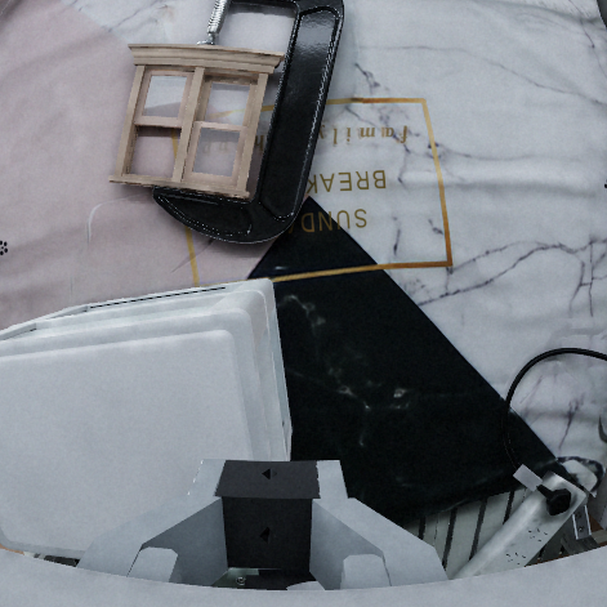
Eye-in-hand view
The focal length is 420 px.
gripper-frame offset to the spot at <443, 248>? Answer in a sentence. From the current fingertip position, the spot at <443, 248> is reached by moving 15.5 cm to the right, 5.7 cm up and 32.2 cm forward.
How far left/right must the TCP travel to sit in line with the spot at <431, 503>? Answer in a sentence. The lateral move that lines the hand up with the spot at <431, 503> is 17.1 cm to the right.
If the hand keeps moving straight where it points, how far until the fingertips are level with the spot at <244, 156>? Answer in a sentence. Along the tool axis, the spot at <244, 156> sits beyond the tool tip by 30.3 cm.
